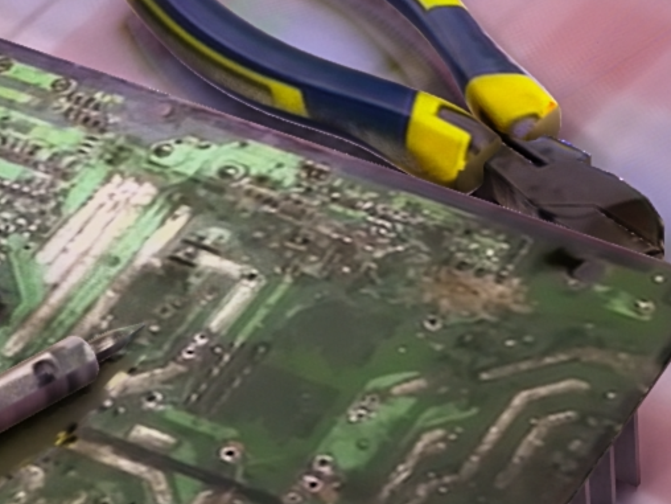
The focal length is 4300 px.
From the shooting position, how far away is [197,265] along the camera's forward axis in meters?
0.941

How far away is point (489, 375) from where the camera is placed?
35.79 inches

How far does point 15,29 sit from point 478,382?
0.711 feet

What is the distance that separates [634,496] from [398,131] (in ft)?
0.383

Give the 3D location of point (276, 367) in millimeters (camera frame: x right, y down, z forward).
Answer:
(-13, 24, 916)

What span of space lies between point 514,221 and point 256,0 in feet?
0.513

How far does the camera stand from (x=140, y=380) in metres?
0.917

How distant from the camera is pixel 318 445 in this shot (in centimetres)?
89.9

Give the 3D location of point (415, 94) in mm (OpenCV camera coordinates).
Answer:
(19, -37, 1017)

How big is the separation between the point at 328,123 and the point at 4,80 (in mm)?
80

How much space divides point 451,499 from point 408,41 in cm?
20.4

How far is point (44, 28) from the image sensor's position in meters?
1.074

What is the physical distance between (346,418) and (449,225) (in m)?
0.061

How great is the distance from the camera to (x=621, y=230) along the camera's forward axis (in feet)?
3.243

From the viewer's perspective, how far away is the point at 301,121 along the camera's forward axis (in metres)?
1.025

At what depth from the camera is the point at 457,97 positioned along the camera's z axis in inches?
41.10

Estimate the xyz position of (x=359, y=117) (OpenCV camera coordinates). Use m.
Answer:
(0.006, -0.032, 1.014)

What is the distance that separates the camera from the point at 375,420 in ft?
2.961
